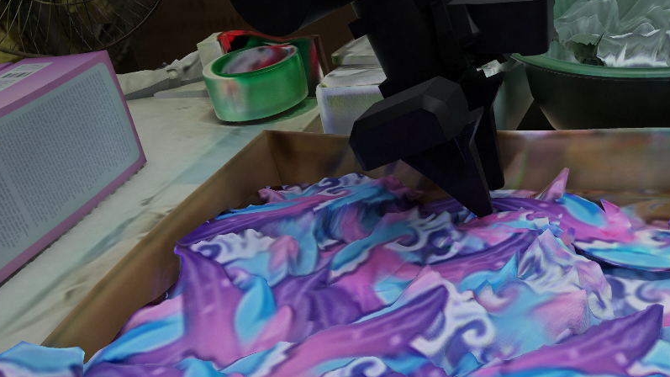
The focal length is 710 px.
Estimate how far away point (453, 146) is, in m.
0.439
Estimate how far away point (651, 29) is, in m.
0.537
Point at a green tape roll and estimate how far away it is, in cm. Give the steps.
Pixel: (258, 73)
Opposite edges: (204, 82), (326, 60)
Size in pixels = √((326 − 204)² + (82 − 60)²) = 124 px
Real size ≈ 13.6 cm
Distance = focal length × real size / size in pixels = 710 × 13.6 / 124 = 77.9 cm
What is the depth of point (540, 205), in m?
0.484
